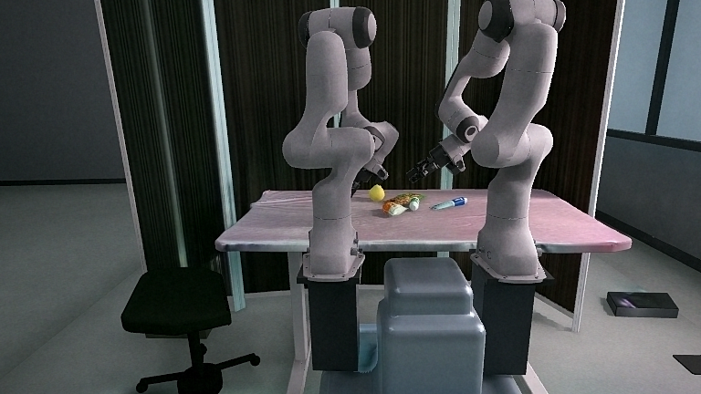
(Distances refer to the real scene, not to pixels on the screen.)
Say how far the point at (235, 229) is from the point at (224, 182).

0.69 meters.

Say how far the point at (440, 150) is from the point at (161, 178).

1.51 meters.

Say how far the point at (149, 320) is from the point at (338, 244).

0.81 meters.

